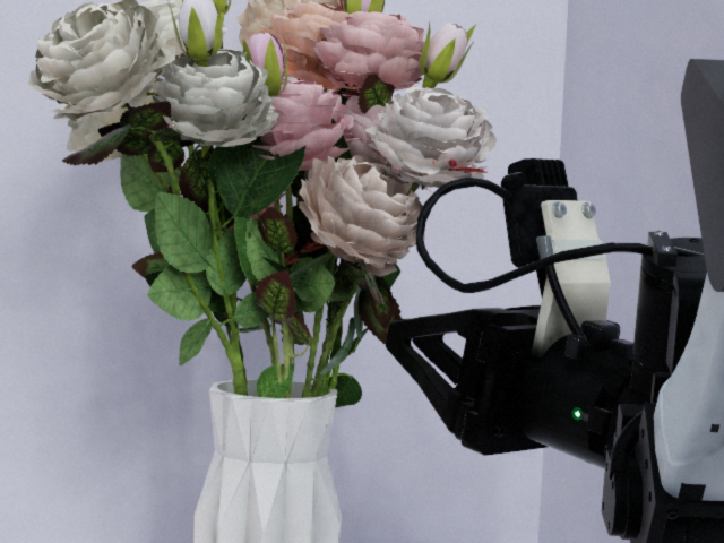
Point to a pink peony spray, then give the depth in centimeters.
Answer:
(276, 230), 113.9 centimeters

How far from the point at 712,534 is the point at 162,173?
419 mm

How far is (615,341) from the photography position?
1.060m

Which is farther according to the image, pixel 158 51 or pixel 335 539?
pixel 335 539

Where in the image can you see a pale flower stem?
(369,204)

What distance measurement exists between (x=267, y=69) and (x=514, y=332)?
0.200 m

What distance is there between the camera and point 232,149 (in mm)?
1137

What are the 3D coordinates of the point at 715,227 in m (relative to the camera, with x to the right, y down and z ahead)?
(0.125, -0.015, 0.761)

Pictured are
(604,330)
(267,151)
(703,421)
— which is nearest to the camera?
(703,421)

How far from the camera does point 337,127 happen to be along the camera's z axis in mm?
1148

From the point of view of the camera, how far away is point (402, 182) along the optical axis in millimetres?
1144

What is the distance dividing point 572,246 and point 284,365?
0.189 m

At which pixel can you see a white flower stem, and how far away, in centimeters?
(196, 105), 109.7 centimeters

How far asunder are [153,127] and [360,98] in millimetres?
121

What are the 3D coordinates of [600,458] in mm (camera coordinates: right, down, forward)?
(116, 91, 1049)

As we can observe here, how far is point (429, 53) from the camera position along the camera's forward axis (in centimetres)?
114.6

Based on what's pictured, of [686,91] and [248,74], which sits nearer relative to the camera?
[686,91]

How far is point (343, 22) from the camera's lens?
118.5 centimetres

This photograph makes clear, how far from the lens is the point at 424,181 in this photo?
43.51 inches

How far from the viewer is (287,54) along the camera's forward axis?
1.215 m
